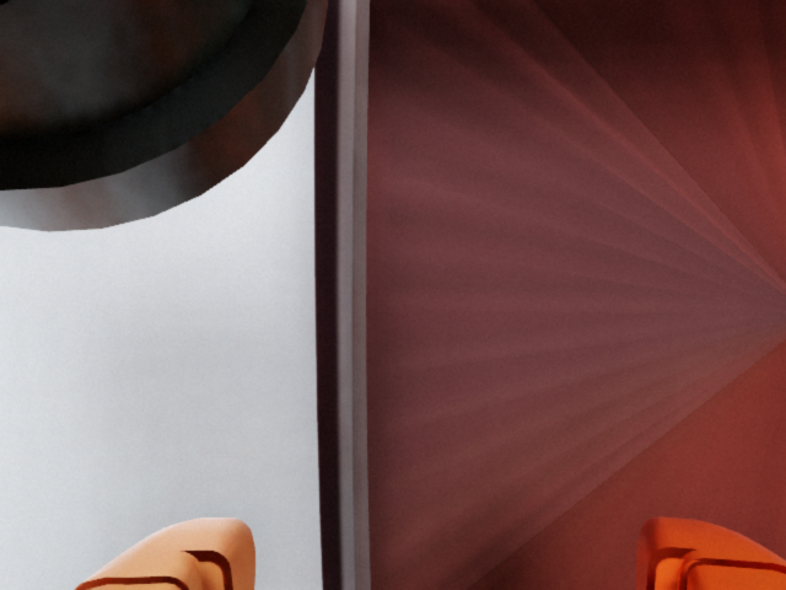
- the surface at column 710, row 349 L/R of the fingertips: Right
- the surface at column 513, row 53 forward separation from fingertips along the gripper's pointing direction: 2 in
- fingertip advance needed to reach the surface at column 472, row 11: 2 in
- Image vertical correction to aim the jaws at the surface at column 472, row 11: Up
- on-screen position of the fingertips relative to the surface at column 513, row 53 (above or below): Below
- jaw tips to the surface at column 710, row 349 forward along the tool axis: 2 in
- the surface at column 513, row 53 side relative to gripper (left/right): Right
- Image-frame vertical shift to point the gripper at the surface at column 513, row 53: Up
